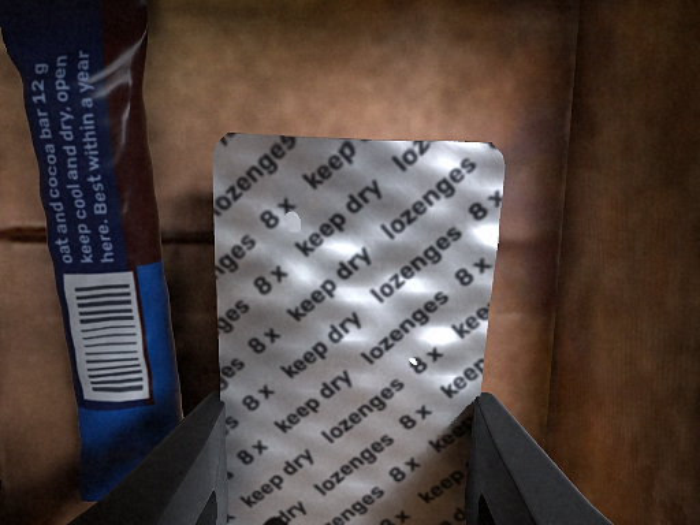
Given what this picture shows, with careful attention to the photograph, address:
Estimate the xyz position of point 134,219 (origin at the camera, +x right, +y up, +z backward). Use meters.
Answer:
(-0.044, 0.009, -0.151)

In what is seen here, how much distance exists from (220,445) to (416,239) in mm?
41

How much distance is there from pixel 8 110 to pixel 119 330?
0.170 ft

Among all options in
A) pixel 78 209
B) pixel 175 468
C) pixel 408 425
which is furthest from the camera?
pixel 78 209

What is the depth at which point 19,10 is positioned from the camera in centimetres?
14.3

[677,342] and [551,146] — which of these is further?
[551,146]

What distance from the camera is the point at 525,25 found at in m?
0.15

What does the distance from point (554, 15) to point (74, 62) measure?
9.9cm

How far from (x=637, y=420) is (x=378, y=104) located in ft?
0.27

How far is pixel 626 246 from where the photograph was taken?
133mm

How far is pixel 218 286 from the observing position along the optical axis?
10.1 centimetres

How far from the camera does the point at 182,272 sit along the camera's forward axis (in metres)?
0.17

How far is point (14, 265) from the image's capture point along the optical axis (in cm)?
16.3

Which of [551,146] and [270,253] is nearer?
[270,253]

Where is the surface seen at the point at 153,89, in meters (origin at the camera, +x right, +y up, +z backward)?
(-0.041, 0.037, -0.155)

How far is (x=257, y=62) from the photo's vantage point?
154 mm

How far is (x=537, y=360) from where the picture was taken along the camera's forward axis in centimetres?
17.6

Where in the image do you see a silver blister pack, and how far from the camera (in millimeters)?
(347, 435), 110 millimeters
